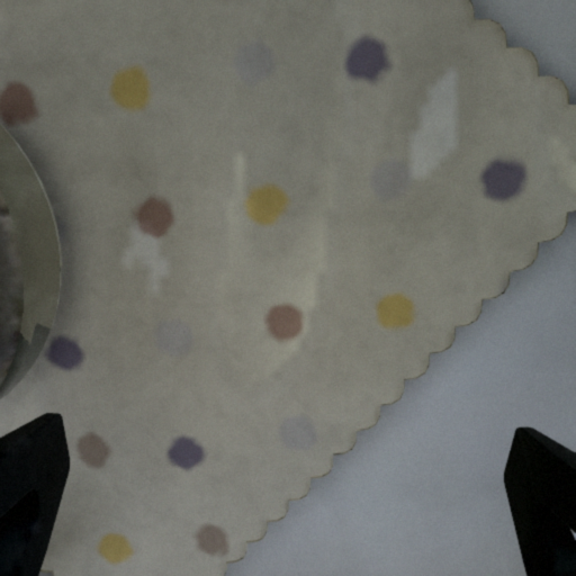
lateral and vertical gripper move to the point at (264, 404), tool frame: 1 cm to the left, 5 cm down.
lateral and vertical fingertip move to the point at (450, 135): 5 cm to the right, 4 cm up.
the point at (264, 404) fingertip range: 8 cm.
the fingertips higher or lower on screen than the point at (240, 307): Lower.
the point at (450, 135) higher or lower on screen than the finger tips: Higher.
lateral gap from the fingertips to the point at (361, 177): 2 cm to the right.
